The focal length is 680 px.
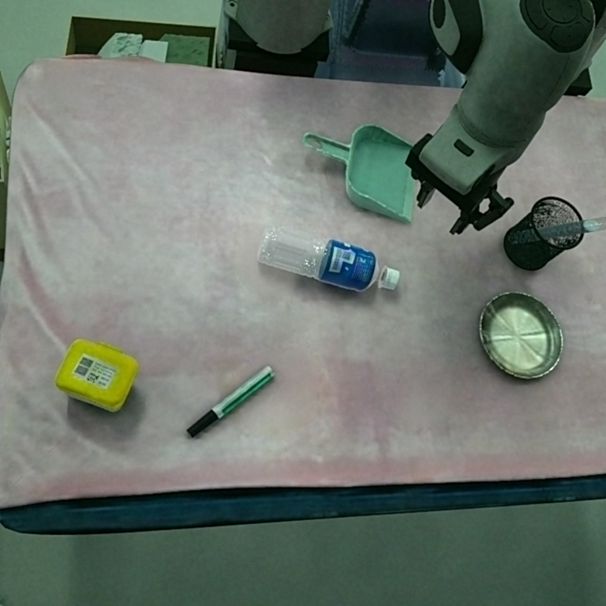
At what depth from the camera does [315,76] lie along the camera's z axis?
59.42 inches

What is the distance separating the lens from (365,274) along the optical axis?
0.982 meters

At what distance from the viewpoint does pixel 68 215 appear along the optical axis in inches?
38.45

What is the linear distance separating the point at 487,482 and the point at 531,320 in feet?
0.892

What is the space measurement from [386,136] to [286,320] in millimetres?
365

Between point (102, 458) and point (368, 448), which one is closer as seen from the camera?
point (102, 458)

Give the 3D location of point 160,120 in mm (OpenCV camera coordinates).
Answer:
(-222, -285, 1062)

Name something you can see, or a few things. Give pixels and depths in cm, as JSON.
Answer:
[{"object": "test tube", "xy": [584, 225], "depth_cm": 102.4}, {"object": "black mesh holder", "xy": [525, 252], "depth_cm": 112.1}, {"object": "metal plate", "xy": [536, 342], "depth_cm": 106.9}, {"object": "clear plastic bottle", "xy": [276, 237], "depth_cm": 96.6}, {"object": "green dustpan", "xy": [384, 157], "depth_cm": 112.7}]

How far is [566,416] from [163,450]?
601 mm

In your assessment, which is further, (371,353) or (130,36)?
(130,36)

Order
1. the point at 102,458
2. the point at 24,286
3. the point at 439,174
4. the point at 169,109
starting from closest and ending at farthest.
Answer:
the point at 439,174, the point at 102,458, the point at 24,286, the point at 169,109

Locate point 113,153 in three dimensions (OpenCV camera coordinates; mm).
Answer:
(-286, -225, 1025)

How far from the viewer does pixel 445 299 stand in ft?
3.486

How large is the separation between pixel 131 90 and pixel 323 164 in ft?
1.059

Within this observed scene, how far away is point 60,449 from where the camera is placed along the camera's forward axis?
0.866 meters

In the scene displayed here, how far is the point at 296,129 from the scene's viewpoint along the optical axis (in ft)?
3.644

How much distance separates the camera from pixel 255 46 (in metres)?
1.132

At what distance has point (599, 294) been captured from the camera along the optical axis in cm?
112.8
